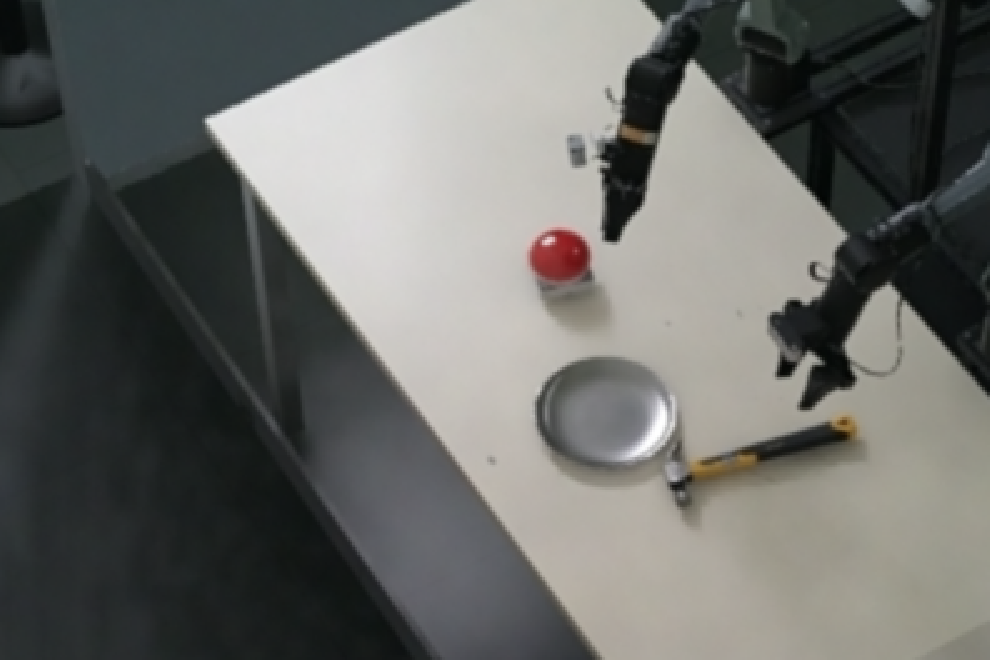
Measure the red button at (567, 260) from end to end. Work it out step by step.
Physical size ≈ 9.2 cm
Opposite edges: (530, 270), (592, 254)
Apparent size = sqrt((592 - 530)^2 + (270 - 254)^2) = 64 px
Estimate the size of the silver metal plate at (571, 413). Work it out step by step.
Physical size ≈ 19.7 cm
Opposite edges: (535, 413), (675, 413)
Apparent size = 675 - 535 = 140 px
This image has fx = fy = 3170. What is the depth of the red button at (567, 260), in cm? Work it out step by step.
Distance = focal length * physical size / apparent size = 3170 * 9.2 / 64 = 455.7 cm
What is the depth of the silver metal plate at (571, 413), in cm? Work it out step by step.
Distance = focal length * physical size / apparent size = 3170 * 19.7 / 140 = 446.1 cm
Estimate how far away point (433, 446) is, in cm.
541.7
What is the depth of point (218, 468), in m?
5.410
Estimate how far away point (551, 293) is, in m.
4.605
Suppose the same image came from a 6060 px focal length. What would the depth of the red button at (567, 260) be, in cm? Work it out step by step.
Distance = focal length * physical size / apparent size = 6060 * 9.2 / 64 = 871.1 cm
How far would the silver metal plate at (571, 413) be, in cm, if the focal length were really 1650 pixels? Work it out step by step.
Distance = focal length * physical size / apparent size = 1650 * 19.7 / 140 = 232.2 cm
